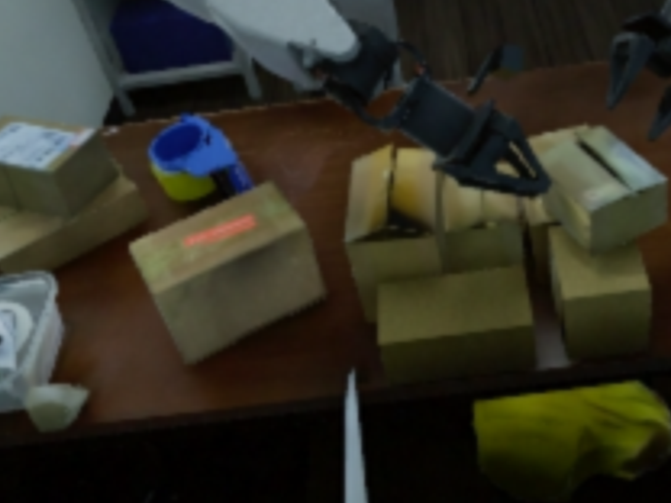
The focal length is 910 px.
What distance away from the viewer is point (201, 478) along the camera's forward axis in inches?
73.14

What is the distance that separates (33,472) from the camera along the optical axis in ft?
6.44

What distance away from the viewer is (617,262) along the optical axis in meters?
0.88

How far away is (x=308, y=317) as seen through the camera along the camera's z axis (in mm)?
1050

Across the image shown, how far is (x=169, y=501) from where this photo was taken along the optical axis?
1838 mm

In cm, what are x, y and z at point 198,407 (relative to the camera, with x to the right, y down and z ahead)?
(-14.0, 16.2, 99.2)

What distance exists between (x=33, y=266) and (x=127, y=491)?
826mm

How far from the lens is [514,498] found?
1.67 m

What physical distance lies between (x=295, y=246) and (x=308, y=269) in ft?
0.13

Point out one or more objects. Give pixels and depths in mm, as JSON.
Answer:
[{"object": "brown cardboard box", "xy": [250, 256], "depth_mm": 983}, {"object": "small box", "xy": [617, 282], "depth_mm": 863}]

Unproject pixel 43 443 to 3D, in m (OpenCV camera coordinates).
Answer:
(-0.318, 0.209, 1.070)

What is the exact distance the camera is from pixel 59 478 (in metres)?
1.94

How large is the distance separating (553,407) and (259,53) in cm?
99.1

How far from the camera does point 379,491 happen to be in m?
1.75
